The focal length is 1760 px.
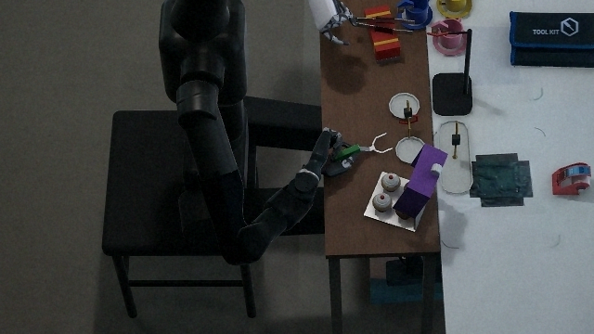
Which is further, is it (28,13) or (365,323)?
(28,13)

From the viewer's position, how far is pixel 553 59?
448.1 centimetres

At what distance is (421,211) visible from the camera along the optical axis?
4.278m

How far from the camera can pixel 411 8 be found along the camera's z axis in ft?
14.945

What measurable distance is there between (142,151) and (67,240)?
0.526 m

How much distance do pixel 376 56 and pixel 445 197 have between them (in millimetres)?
428

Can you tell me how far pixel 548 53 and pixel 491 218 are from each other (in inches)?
19.44

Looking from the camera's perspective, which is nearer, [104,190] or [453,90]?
[453,90]

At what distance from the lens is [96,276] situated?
5.085 m

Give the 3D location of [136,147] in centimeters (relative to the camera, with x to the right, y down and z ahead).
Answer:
(-43.4, -5.2, 477.1)

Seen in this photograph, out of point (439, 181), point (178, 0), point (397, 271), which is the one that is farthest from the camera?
point (397, 271)

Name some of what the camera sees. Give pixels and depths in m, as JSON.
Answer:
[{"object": "black stand", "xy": [450, 102], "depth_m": 4.446}, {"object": "long platter", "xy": [450, 181], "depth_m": 4.338}, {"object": "plate", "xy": [409, 106], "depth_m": 4.454}, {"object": "black case", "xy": [541, 29], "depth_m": 4.504}, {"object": "red tape dispenser", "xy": [583, 170], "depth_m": 4.258}, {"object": "red striped box", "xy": [391, 44], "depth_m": 4.486}]

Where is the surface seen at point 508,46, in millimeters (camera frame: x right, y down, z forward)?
(544, -310, 4539)

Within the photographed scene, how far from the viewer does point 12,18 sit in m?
5.566

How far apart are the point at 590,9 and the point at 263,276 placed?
4.010 feet

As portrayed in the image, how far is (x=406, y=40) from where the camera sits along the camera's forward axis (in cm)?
456.1

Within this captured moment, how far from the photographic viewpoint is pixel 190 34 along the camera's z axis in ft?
13.268

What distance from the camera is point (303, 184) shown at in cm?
418.9
